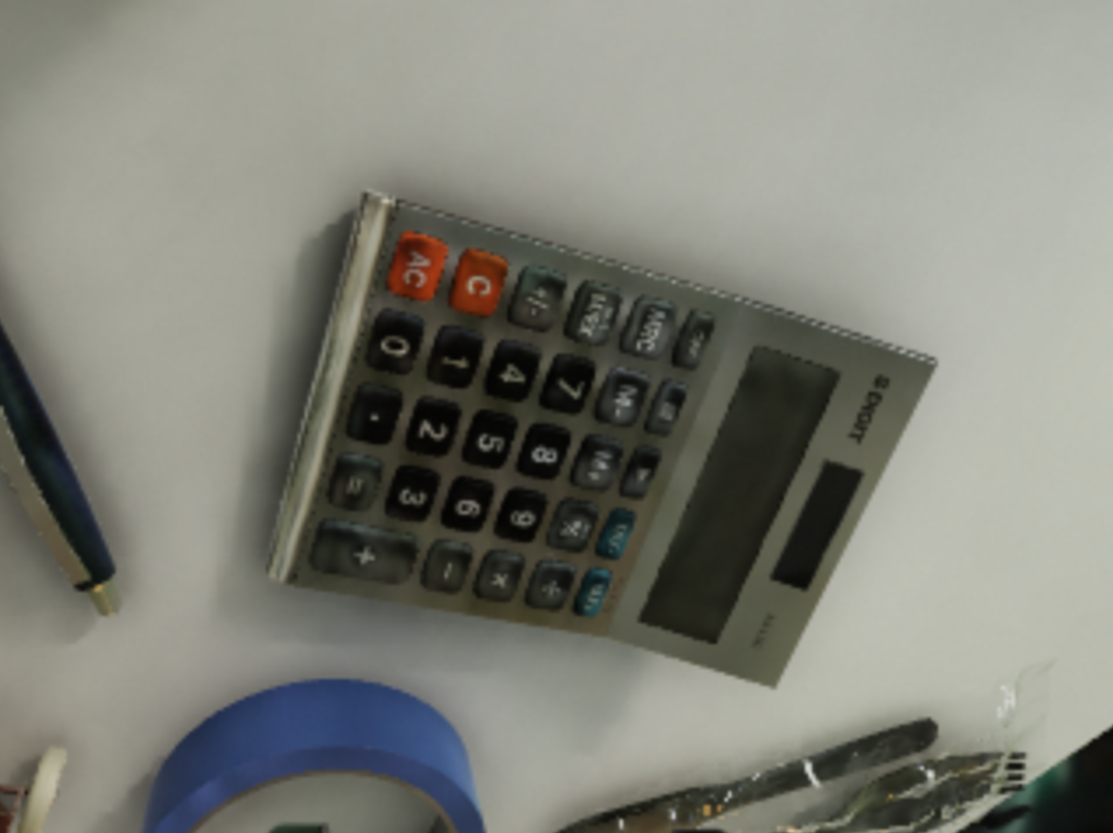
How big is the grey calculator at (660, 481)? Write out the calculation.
Real span ≈ 14.0 cm
Edge pixels: (311, 382), (850, 535)
Apparent span = √((850 − 311)² + (535 − 382)²) = 560 px
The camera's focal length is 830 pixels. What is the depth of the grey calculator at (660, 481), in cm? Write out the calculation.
Distance from the camera = focal length × real span ÷ apparent span = 830 × 14.0 ÷ 560 = 20.8 cm
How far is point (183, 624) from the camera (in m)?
0.216
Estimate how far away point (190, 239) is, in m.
0.182
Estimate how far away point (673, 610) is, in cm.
22.0
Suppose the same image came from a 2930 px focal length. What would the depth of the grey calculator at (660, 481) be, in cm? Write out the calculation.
Distance from the camera = focal length × real span ÷ apparent span = 2930 × 14.0 ÷ 560 = 73.2 cm
